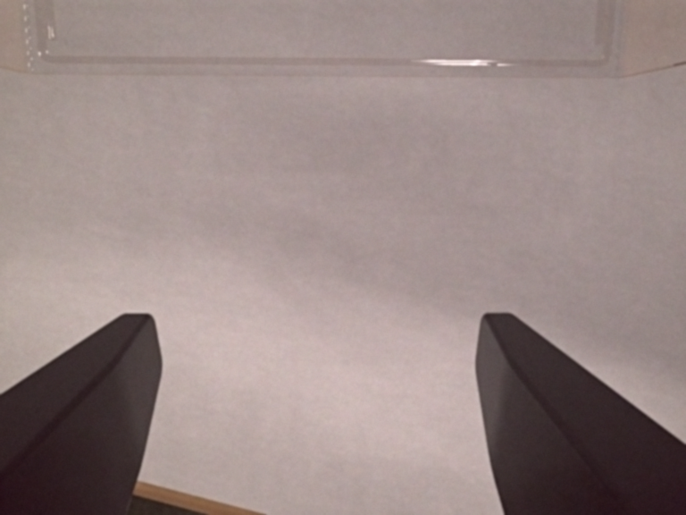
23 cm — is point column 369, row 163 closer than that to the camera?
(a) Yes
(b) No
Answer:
a
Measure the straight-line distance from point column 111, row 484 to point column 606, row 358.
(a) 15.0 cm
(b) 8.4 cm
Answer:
a
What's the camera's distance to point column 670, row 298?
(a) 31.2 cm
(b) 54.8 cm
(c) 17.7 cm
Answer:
c
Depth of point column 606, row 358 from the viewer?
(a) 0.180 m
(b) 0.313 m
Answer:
a
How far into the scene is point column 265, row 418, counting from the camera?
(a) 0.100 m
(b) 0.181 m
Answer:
b
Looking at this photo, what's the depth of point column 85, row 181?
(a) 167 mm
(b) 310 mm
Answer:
a
